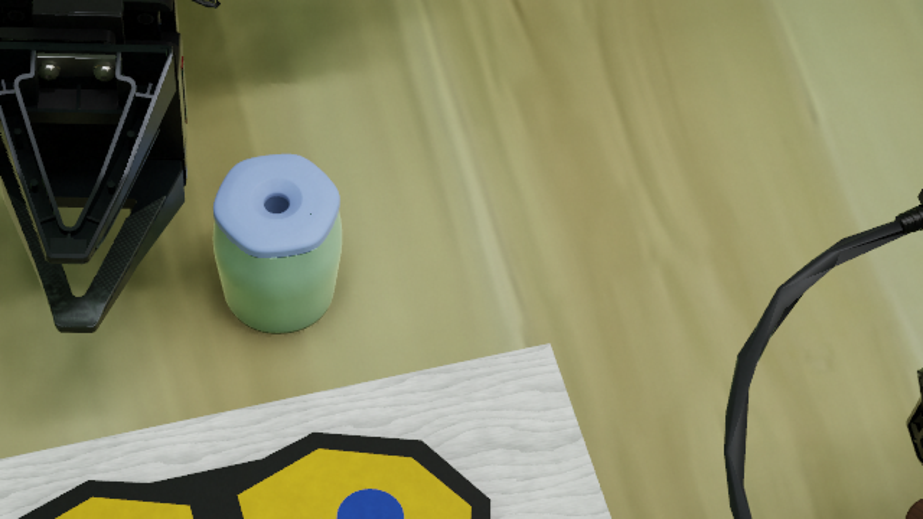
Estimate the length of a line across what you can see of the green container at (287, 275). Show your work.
Real size: about 4.4 cm
Opposite edges: (220, 280), (337, 272)
Size in pixels = sqrt((337 - 220)^2 + (280 - 272)^2) = 117 px
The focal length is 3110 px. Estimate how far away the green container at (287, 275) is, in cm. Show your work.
Depth = focal length * real size / size in pixels = 3110 * 4.4 / 117 = 117.0 cm
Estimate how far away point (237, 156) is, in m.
1.233
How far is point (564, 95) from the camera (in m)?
1.256
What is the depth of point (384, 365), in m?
1.176
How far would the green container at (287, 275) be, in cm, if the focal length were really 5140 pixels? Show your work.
Depth = focal length * real size / size in pixels = 5140 * 4.4 / 117 = 193.3 cm
